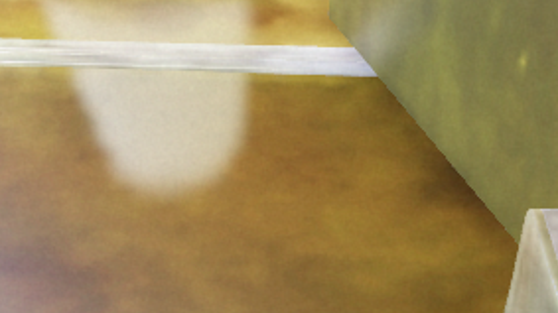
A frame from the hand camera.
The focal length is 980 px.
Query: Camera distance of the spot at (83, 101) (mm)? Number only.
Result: 296
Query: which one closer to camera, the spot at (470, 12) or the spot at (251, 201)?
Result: spot at (470, 12)
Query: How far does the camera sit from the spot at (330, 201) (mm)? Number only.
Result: 272
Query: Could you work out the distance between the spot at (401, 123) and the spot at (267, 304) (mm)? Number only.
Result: 72
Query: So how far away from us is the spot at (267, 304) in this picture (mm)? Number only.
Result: 253
